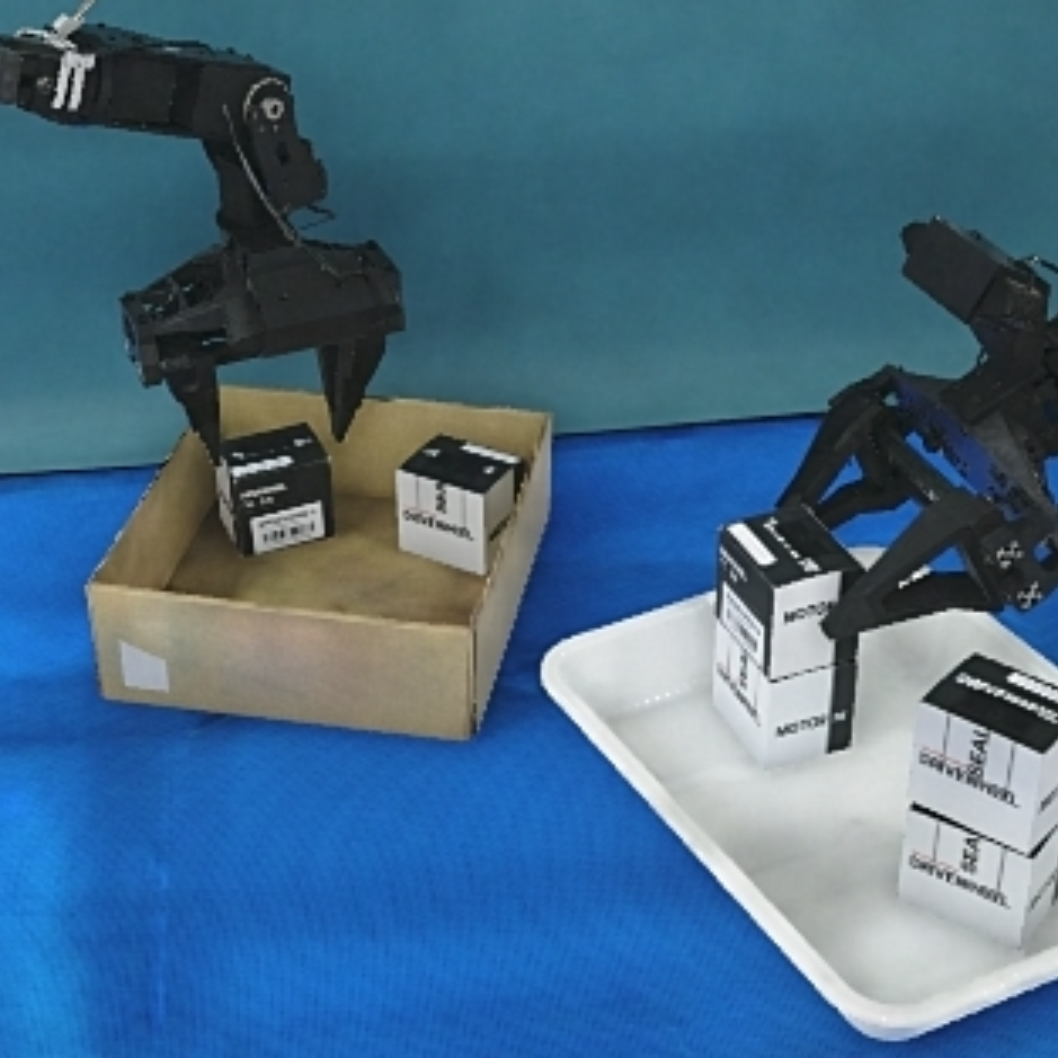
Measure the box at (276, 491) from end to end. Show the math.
Actual size ≈ 6.9 cm
Edges: (263, 433), (288, 546)
Apparent size = √((288 − 263)² + (546 − 433)²) = 116 px
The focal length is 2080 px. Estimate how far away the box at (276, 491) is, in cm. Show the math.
Depth = focal length × actual size ÷ apparent size = 2080 × 6.9 ÷ 116 = 123.7 cm
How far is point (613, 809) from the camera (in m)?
1.02
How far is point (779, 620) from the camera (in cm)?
98.1
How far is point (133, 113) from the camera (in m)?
1.03
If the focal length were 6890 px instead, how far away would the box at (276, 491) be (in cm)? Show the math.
Depth = focal length × actual size ÷ apparent size = 6890 × 6.9 ÷ 116 = 409.8 cm
